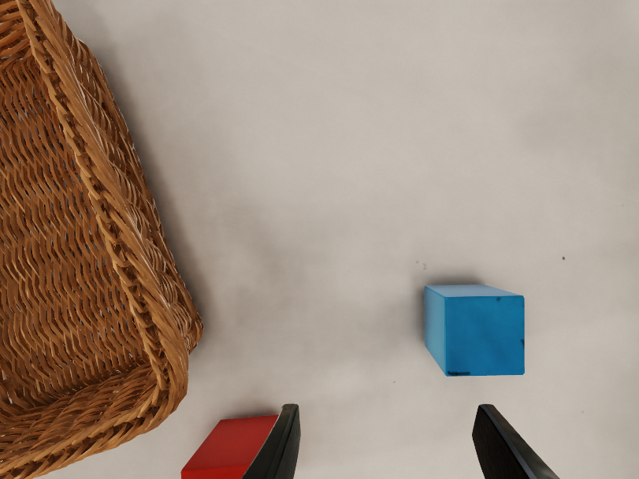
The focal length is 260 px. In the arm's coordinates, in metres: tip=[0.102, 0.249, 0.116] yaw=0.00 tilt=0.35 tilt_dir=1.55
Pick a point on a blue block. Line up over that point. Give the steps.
Blue block: at (484, 335)
Going straight down, the gripper lands at: (372, 339)
Gap right in the picture: about 0.066 m
Gap up in the picture: about 0.021 m
Picture right, in the arm's axes = (cos(yaw), sin(yaw)) = (cos(0.00), sin(0.00)) = (1.000, 0.000)
Picture up, in the arm's axes = (-sin(yaw), cos(yaw)) = (0.000, 1.000)
Move = gap right * picture right + gap up * picture up = 0.066 * (1.000, 0.000) + 0.021 * (0.000, 1.000) = (0.066, 0.021) m
New position = tip + move = (0.102, 0.249) + (0.066, 0.021) = (0.168, 0.270) m
Length of the move = sqrt(0.066^2 + 0.021^2) = 0.069 m
Lined up before the move (within 0.02 m)? 0.069 >= 0.02, so no
